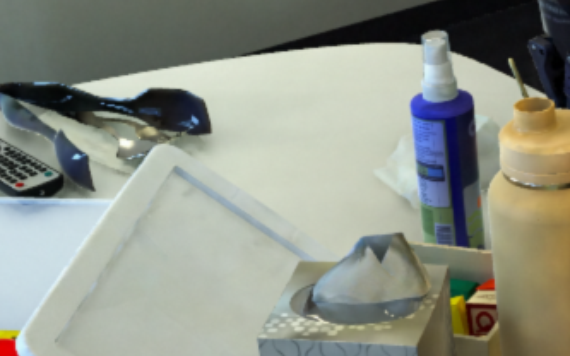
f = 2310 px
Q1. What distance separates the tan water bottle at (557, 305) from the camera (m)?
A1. Somewhere near 1.51 m.

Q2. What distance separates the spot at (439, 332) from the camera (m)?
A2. Somewhere near 1.54 m.

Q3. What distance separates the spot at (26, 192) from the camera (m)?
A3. Somewhere near 2.05 m.

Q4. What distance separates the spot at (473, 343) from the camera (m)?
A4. Somewhere near 1.63 m.

